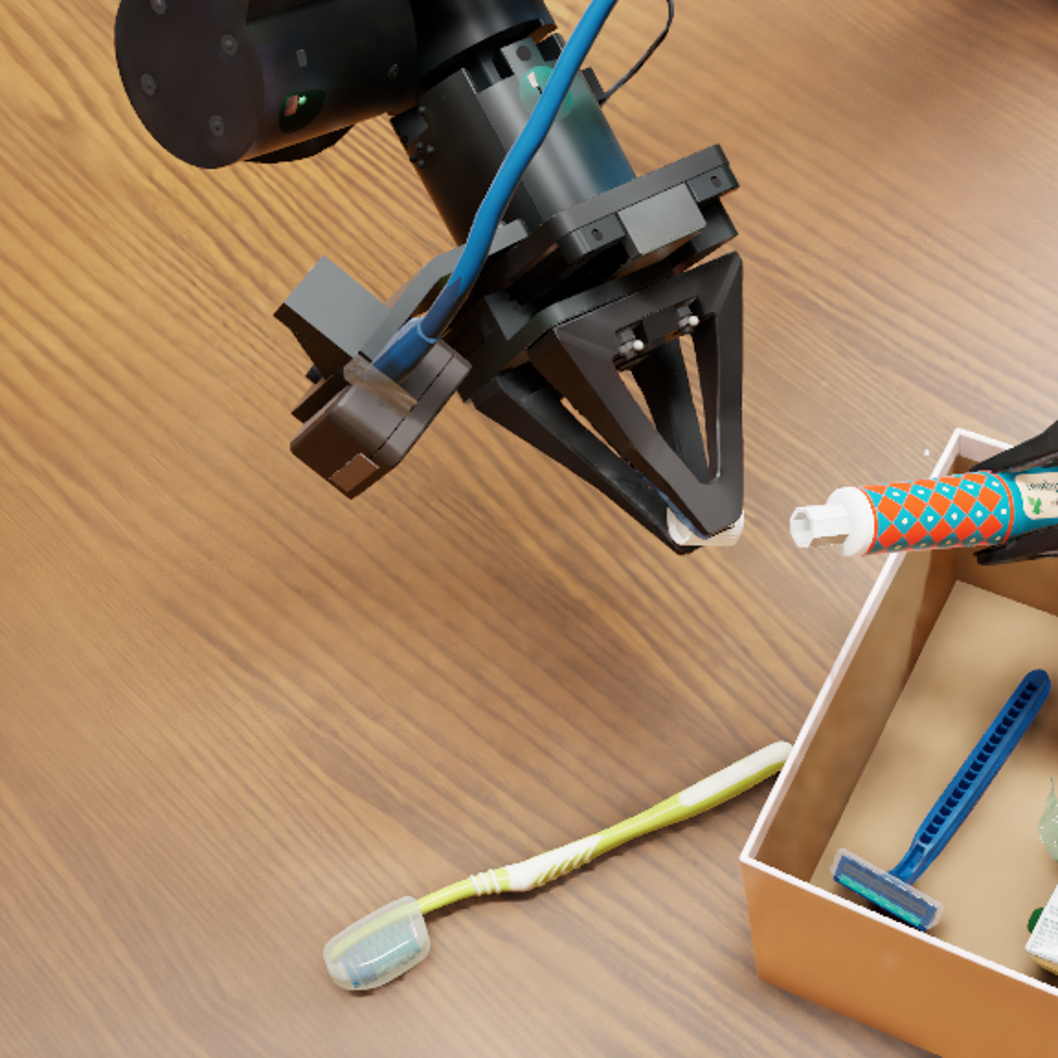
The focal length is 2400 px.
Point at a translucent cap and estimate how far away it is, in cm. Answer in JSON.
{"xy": [390, 935], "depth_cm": 86.2}
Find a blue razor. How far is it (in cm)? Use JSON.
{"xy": [976, 766], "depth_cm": 88.9}
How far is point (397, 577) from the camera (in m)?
0.964
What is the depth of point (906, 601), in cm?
87.1
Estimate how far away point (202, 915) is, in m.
0.892
